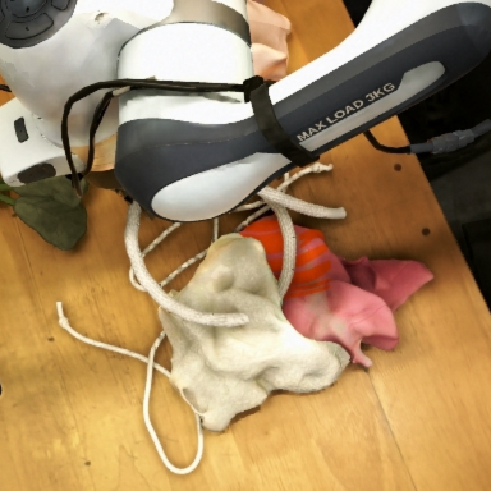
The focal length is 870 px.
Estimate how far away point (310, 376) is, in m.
0.871
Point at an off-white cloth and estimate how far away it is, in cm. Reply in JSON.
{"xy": [239, 272], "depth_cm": 87.5}
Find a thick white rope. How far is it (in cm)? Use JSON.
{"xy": [136, 209], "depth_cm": 86.1}
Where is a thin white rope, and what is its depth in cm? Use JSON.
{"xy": [74, 334], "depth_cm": 93.0}
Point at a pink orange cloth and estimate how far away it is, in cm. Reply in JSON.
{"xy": [334, 283], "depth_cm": 87.5}
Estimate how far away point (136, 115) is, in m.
0.560
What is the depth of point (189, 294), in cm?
87.9
